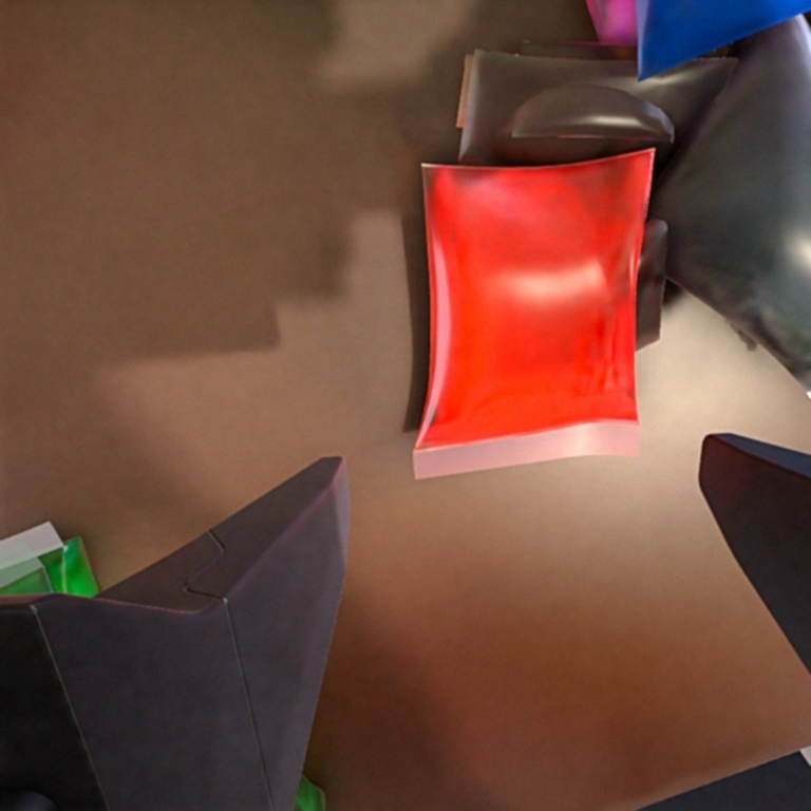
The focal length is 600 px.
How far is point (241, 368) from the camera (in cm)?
15.5
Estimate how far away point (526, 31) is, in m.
0.126
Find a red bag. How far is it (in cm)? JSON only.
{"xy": [528, 288], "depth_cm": 12.6}
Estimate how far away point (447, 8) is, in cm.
12.4
